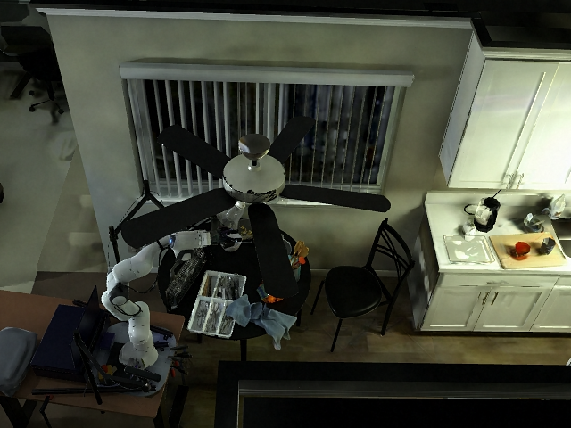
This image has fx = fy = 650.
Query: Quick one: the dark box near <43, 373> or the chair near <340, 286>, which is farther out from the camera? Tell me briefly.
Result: The chair, it's more distant.
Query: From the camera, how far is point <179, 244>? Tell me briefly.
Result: 314 centimeters or so.
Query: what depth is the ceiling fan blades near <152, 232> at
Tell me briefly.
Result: It's about 288 centimeters away.
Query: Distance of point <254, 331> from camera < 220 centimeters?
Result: No
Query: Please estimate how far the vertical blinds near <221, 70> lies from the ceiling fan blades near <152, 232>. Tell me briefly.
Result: My estimate is 145 centimeters.
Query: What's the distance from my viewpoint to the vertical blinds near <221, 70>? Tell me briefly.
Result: Roughly 395 centimeters.
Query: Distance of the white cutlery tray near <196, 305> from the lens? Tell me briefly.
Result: It's 428 centimeters away.
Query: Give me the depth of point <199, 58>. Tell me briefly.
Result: Somewhere near 394 centimeters.
